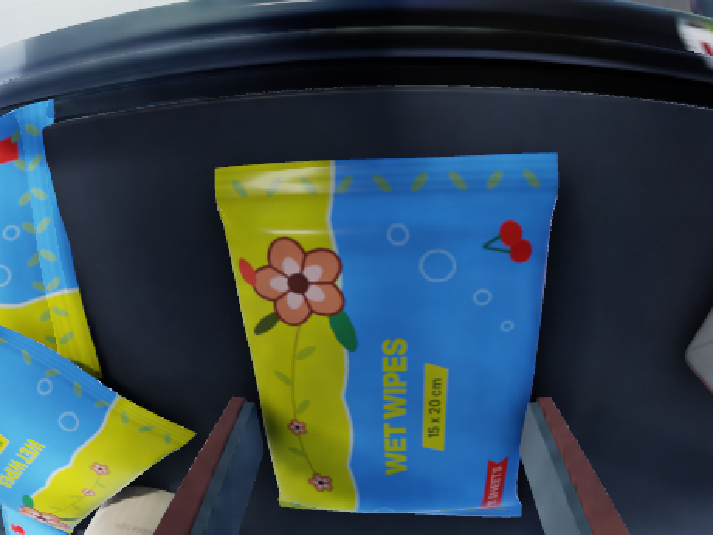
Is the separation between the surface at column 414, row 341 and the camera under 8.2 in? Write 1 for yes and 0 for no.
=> 1
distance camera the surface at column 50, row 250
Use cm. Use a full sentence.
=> The range from the camera to the surface at column 50, row 250 is 13.3 cm.
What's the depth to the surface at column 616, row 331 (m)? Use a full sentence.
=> From where the picture was taken, the surface at column 616, row 331 is about 0.135 m away.
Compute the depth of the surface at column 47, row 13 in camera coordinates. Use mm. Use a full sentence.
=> From where the picture was taken, the surface at column 47, row 13 is about 997 mm away.
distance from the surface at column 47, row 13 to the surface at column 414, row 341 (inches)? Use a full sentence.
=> The segment joining the surface at column 47, row 13 and the surface at column 414, row 341 has a length of 55.7 in.
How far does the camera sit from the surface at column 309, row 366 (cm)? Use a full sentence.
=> Along the camera's viewing axis, the surface at column 309, row 366 is 12.9 cm out.
